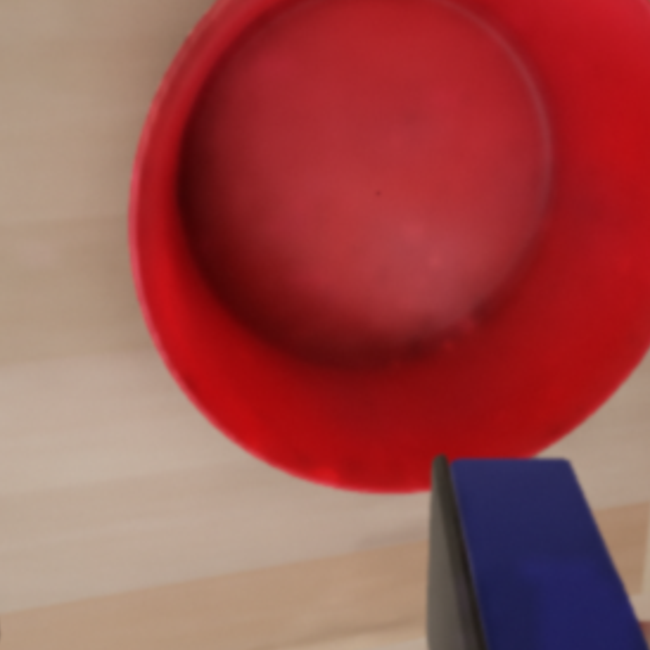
Euclidean distance the spot at x=534, y=231 to the spot at x=326, y=423 (m) = 0.075
the spot at x=259, y=518 ↔ the spot at x=421, y=183 distance (m) = 0.098
the red bowl at x=338, y=141 depth from viewpoint (m) = 0.209
the spot at x=259, y=518 depth from viewpoint (m) = 0.243
the spot at x=534, y=231 observed depth (m) = 0.229
